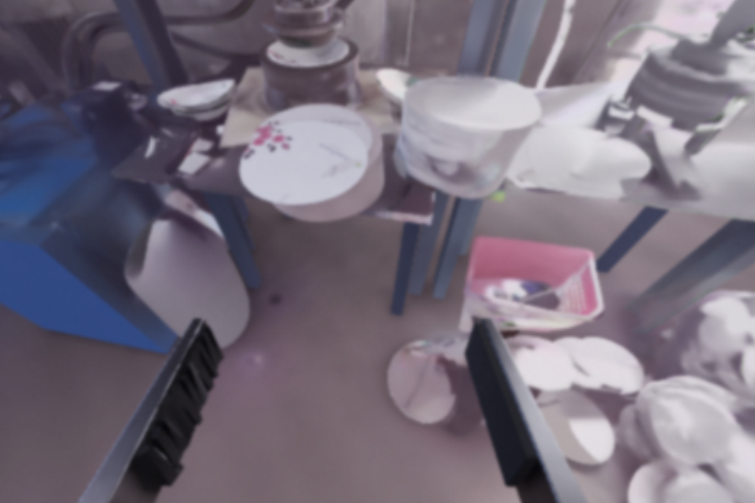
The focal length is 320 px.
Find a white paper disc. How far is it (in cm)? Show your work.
Position in the image: (308, 151)
Endpoints: (240, 162), (367, 162)
Span in the image = 367 - 240 = 127 px
Real span ~ 19.5 cm
Depth = focal length * real span / span in the image = 320 * 19.5 / 127 = 49.1 cm
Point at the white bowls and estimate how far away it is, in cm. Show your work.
Position in the image: (699, 424)
Endpoints: (696, 478), (720, 391)
Span in the image = sqrt((720 - 696)**2 + (478 - 391)**2) = 90 px
Real span ~ 22.8 cm
Depth = focal length * real span / span in the image = 320 * 22.8 / 90 = 81.1 cm
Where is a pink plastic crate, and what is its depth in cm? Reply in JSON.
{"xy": [518, 297], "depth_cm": 95.4}
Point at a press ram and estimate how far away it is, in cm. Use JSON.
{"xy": [314, 27], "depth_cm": 58.1}
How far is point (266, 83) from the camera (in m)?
0.672
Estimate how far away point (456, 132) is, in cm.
47.8
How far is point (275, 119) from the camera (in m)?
0.555
